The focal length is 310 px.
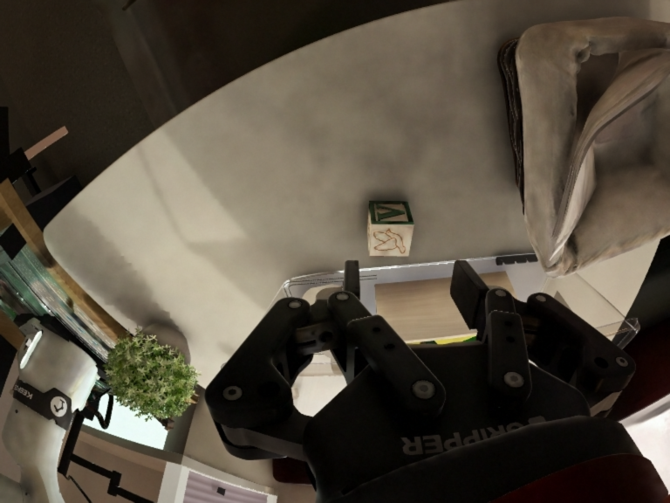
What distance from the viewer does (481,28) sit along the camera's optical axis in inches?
5.44

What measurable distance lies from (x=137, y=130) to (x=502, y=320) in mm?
1202

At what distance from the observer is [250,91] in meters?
0.17

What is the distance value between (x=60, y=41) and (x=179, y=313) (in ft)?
3.98

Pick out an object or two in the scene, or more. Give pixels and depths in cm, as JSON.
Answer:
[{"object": "green potted plant", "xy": [143, 370], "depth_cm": 27.8}]

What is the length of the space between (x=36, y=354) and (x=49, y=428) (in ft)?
0.40

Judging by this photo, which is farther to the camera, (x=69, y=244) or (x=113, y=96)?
(x=113, y=96)

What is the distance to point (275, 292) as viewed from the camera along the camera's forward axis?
0.30 meters

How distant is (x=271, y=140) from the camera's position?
0.650ft

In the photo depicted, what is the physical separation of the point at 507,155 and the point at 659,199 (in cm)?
13.7

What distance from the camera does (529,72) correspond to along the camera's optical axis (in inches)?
3.87

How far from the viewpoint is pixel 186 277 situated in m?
0.29

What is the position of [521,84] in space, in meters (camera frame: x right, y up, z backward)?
(0.089, 0.080, -0.112)

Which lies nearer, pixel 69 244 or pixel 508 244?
pixel 508 244

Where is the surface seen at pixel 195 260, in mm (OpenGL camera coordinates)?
(-136, -9, -278)

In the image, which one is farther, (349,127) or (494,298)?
(349,127)

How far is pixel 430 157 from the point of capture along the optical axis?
0.662 ft

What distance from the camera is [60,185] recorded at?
831mm
